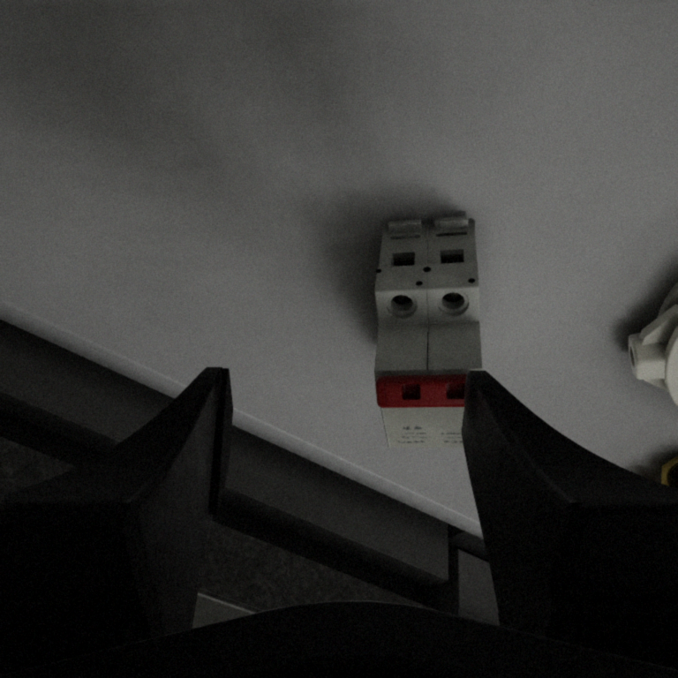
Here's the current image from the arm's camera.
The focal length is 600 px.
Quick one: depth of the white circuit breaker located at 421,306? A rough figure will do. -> 20 cm.
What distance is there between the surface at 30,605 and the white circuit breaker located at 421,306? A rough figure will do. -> 14 cm.
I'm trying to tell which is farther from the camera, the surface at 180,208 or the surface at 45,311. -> The surface at 45,311.
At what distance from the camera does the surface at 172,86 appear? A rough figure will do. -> 20 cm.
